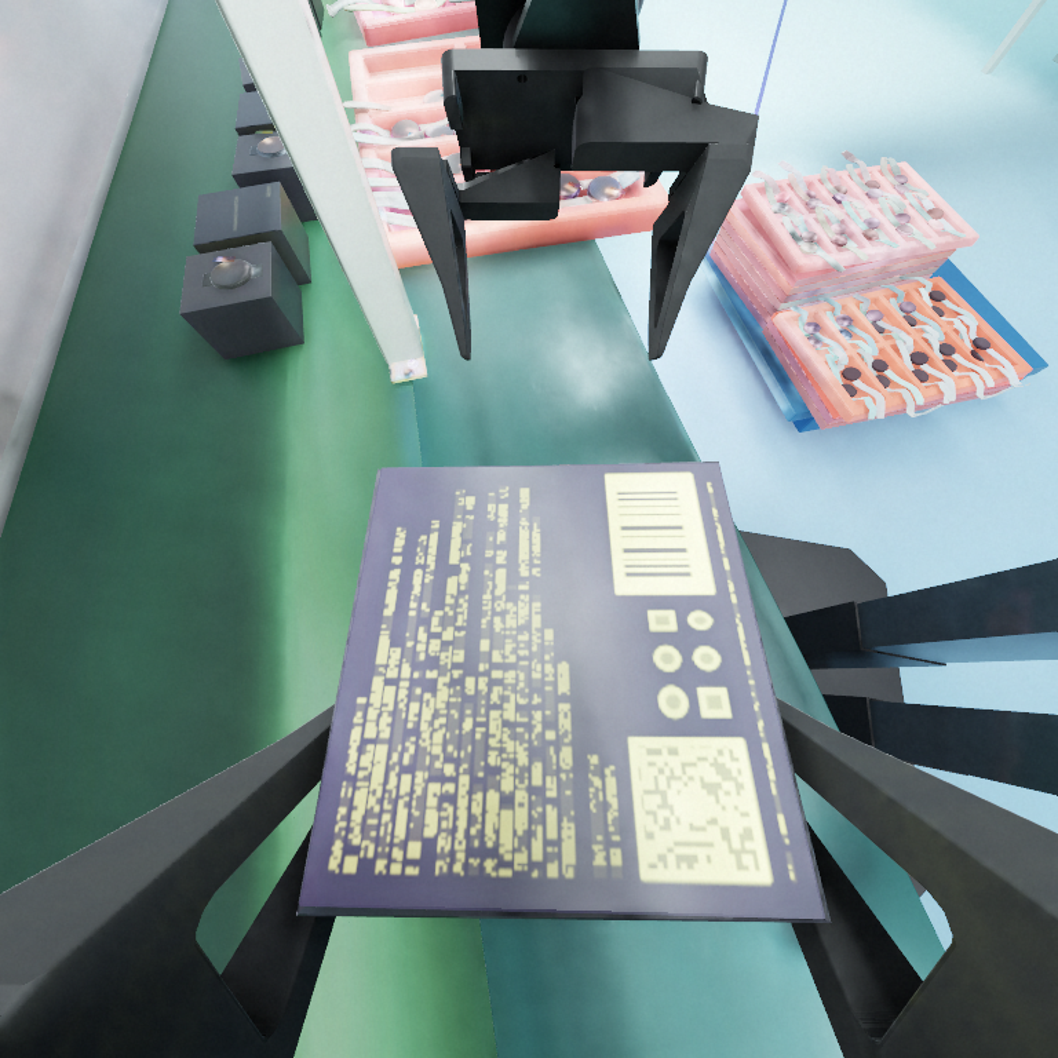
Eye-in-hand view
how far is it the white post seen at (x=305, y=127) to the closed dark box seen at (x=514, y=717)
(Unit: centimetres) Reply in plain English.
Taking depth into account, the white post seen at (x=305, y=127) and the closed dark box seen at (x=514, y=717) are 36.2 centimeters apart.
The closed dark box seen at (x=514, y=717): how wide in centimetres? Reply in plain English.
A gripper closing on the closed dark box seen at (x=514, y=717) needs an opening of about 8.9 centimeters.
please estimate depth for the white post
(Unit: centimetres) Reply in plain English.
The distance from the camera to the white post is 23.6 centimeters.
